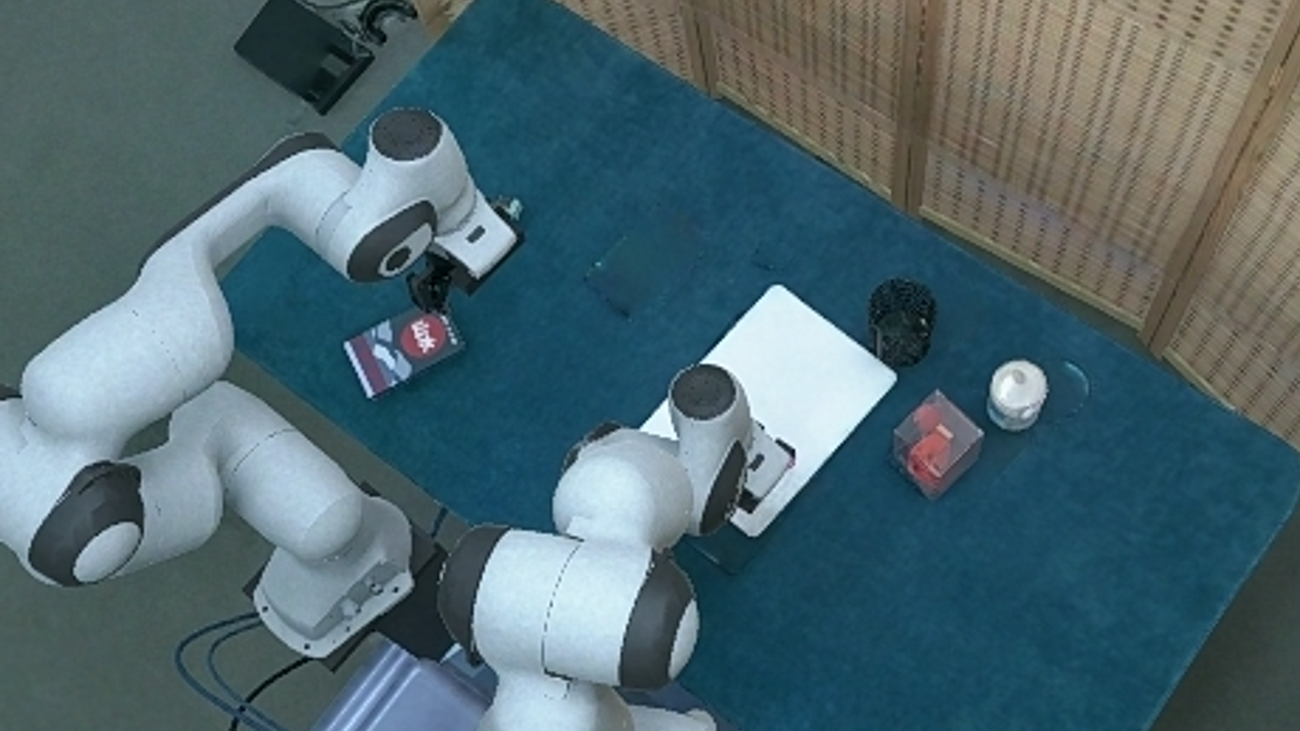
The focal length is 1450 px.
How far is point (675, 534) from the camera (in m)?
1.310
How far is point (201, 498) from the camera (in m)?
1.474
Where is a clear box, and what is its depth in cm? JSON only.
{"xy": [937, 444], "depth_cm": 181.9}
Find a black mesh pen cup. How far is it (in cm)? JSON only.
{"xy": [892, 328], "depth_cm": 198.8}
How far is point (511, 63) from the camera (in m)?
2.200
